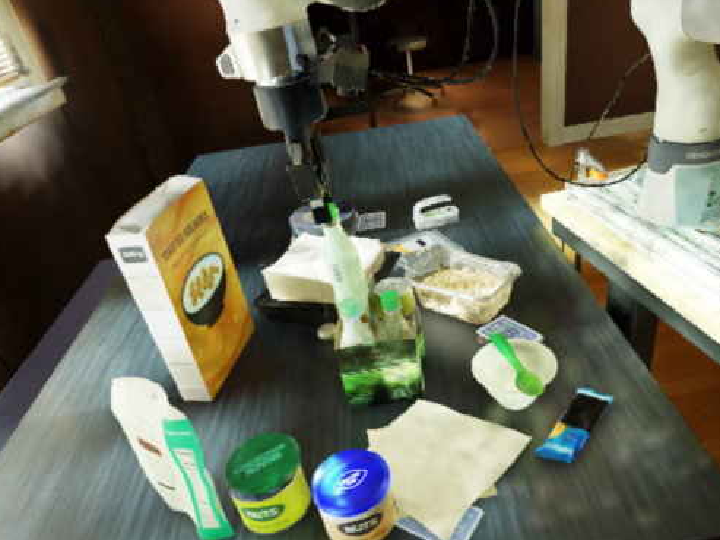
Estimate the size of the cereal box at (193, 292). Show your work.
Real size ~ 30.1 cm
Endpoints: (147, 195), (230, 369)
Size in pixels = sqrt((230 - 147)**2 + (369 - 195)**2) = 193 px
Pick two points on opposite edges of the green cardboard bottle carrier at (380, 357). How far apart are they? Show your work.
Real size ~ 18.4 cm
Endpoints: (369, 278), (387, 403)
Size in pixels = sqrt((387 - 369)**2 + (403 - 278)**2) = 126 px
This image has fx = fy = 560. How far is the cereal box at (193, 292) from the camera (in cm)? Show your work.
Distance = focal length * real size / size in pixels = 560 * 30.1 / 193 = 87.3 cm
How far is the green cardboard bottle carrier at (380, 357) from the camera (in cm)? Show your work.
Distance = focal length * real size / size in pixels = 560 * 18.4 / 126 = 81.8 cm
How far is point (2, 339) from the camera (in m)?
1.626
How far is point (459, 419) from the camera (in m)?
0.778
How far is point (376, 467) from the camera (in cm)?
64.3
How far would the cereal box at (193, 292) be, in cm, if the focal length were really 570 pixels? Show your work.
Distance = focal length * real size / size in pixels = 570 * 30.1 / 193 = 88.9 cm
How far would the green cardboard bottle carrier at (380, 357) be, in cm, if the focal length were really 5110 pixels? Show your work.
Distance = focal length * real size / size in pixels = 5110 * 18.4 / 126 = 746.2 cm
